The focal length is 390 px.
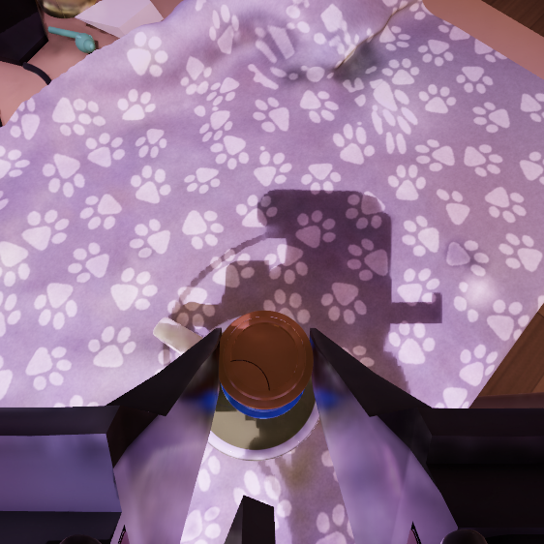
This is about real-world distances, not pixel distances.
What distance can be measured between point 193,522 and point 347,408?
0.725 feet

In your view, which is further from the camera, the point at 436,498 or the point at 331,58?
the point at 331,58

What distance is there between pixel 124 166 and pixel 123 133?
3.9cm

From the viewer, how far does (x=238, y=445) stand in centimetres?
19.4

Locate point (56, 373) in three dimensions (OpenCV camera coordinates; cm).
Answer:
(-16.1, 7.6, 28.2)

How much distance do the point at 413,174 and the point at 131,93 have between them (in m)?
0.268

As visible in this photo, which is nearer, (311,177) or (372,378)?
(372,378)

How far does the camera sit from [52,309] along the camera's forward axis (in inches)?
11.82

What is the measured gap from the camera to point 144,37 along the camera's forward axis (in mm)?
338

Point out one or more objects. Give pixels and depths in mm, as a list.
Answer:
- black angular container (7, 40): 391 mm

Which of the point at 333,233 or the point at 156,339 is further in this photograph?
the point at 333,233

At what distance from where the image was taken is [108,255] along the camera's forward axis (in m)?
0.317

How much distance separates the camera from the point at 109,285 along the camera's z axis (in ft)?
1.004

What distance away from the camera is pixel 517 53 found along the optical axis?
41.9 centimetres

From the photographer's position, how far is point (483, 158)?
1.193 feet

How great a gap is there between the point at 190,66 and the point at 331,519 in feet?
1.303

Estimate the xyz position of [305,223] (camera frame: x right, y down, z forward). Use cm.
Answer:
(2.8, -4.2, 33.5)

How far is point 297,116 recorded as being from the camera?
0.376 m
